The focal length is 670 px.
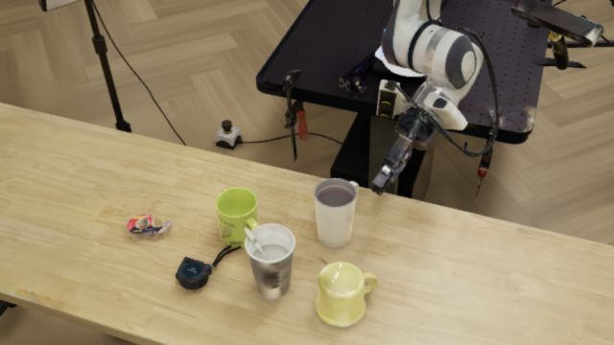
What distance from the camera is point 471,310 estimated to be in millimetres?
1260

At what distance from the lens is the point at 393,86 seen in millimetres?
1271

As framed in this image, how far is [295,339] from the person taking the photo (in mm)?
1218

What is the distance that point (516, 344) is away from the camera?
1205mm

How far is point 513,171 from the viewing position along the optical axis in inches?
99.65

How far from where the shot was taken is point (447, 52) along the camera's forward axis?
48.38 inches

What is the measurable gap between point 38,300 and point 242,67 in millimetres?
1929

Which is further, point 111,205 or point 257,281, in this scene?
point 111,205

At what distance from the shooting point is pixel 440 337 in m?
1.217

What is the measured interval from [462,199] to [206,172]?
1186mm

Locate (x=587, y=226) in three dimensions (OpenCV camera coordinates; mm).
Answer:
(978, 189, 2319)

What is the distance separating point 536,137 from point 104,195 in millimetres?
1822

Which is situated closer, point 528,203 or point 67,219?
point 67,219

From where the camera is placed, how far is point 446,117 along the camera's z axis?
1273 mm

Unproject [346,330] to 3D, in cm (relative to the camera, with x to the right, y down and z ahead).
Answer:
(7.4, 29.2, 123.2)

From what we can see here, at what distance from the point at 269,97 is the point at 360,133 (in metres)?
0.902

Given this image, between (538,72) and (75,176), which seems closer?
(75,176)

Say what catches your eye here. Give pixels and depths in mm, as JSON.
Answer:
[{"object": "stop button", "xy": [229, 142], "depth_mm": 2616}, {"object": "green cup", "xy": [230, 213], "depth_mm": 1419}, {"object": "white cup", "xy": [331, 232], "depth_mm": 1342}, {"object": "tape measure", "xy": [194, 273], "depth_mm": 1290}, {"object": "gray cup", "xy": [269, 272], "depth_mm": 1207}, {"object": "yellow cup", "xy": [336, 310], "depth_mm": 1209}]
